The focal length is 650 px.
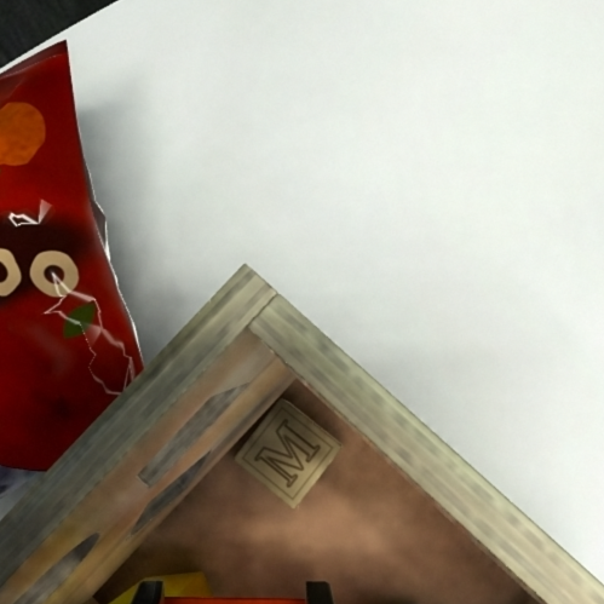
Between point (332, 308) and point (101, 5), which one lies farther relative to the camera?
point (101, 5)

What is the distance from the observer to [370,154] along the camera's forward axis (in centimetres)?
28.8

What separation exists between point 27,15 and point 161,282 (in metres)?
1.15

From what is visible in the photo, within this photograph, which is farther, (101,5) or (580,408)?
(101,5)

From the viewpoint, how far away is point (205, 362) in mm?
131

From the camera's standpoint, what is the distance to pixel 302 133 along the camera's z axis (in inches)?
11.52

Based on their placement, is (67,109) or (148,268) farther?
(148,268)

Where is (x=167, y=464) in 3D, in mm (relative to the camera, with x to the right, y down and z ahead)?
(-38, 46, 183)

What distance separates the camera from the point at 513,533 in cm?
12.1

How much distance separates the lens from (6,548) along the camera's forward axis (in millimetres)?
127

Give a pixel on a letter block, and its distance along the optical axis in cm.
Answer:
(300,446), 23.2 cm

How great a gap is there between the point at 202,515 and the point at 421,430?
158mm

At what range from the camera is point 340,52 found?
11.76 inches

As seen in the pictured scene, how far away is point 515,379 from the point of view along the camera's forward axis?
0.27 metres

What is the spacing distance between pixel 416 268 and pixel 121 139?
144 millimetres

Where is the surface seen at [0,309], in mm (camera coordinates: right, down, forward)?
(-98, 2, 209)

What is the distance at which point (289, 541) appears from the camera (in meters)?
0.25

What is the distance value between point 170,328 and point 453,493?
18.0 cm
